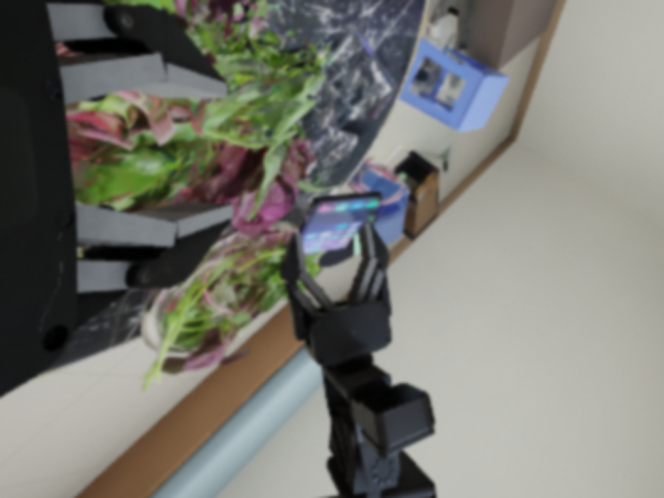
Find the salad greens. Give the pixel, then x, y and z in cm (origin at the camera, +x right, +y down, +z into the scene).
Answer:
[247,286], at (-10.1, 4.0, 55.5)

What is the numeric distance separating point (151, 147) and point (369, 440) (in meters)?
0.289

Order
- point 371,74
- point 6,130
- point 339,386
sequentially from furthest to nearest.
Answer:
point 371,74
point 339,386
point 6,130

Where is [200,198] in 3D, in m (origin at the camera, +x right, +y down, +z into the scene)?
(-0.119, -0.061, 0.384)

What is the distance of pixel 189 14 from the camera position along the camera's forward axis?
0.787 feet

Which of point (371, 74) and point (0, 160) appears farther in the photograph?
point (371, 74)

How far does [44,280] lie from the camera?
0.253 feet

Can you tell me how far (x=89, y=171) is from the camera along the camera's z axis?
0.305m

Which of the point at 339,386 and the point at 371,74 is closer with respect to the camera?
the point at 339,386

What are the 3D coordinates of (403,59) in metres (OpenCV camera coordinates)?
(0.125, -0.307, 0.497)

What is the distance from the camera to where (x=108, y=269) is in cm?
11.4

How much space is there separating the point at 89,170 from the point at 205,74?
0.213 metres

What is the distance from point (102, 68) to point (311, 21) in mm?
345

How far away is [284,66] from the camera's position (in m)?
0.381

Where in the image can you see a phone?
(347,211)

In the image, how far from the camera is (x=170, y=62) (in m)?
0.118

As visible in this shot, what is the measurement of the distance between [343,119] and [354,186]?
59.53 inches

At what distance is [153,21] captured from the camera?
0.109m

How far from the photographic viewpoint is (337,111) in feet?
1.619
